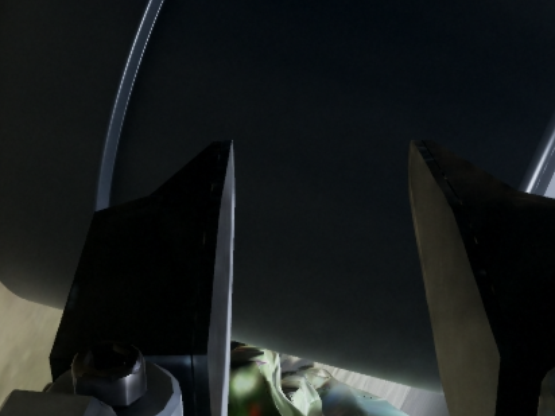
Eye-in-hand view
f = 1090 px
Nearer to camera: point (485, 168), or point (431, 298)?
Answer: Point (431, 298).
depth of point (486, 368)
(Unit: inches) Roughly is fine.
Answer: 3in.
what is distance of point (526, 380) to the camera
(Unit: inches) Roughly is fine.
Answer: 3in.
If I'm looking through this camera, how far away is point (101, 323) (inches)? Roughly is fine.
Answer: 3in.
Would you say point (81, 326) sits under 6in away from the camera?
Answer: Yes.
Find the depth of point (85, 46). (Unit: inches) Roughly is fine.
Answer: 12in.
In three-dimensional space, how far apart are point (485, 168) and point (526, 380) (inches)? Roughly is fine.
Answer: 9in.
